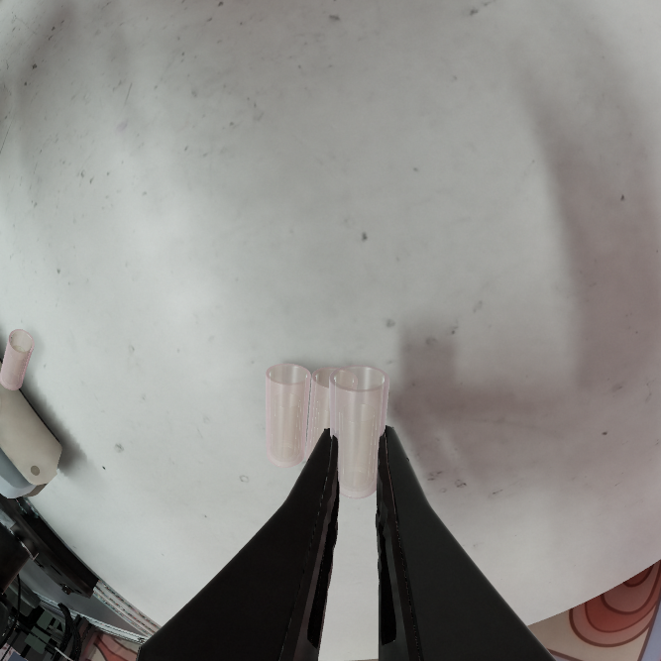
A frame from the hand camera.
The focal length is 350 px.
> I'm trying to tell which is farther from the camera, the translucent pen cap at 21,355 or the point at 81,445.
The point at 81,445
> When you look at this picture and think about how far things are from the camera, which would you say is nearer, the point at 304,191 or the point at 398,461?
The point at 398,461
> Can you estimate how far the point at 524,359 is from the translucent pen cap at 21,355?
22.5 cm
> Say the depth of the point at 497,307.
11.1 cm
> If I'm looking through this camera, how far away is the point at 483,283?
10.8 cm
